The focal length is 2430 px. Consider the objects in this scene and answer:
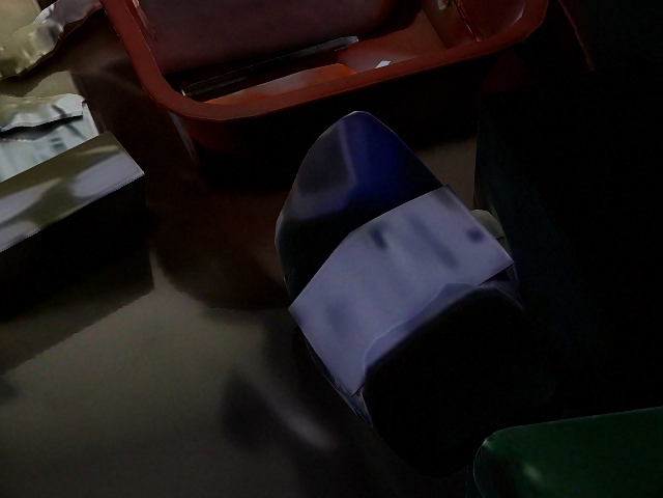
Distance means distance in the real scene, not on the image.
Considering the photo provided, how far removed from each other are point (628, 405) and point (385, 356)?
161mm

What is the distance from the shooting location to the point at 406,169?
5.002 ft

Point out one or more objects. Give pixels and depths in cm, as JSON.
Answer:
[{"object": "mailer", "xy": [387, 321], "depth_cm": 145.0}, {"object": "cardboard parcel", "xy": [86, 180], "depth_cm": 160.7}]

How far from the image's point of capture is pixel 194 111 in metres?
1.600

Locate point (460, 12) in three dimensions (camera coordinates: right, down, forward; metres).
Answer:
(0.094, -0.171, 1.768)

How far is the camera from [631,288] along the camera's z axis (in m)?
1.453

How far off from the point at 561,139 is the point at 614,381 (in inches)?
6.71

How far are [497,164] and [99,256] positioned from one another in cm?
27.6

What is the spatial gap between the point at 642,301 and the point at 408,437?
0.165 meters

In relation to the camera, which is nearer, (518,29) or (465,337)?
(465,337)

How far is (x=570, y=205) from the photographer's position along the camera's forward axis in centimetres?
150.3

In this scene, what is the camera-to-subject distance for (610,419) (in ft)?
4.478

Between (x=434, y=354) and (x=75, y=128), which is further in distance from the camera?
(x=75, y=128)

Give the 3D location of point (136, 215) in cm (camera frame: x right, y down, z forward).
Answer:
(-13.1, -2.3, 163.1)

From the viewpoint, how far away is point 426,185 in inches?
59.52

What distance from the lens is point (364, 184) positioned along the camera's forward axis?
1.528 metres

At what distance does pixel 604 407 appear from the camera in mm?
1487

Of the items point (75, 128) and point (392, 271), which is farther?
point (75, 128)
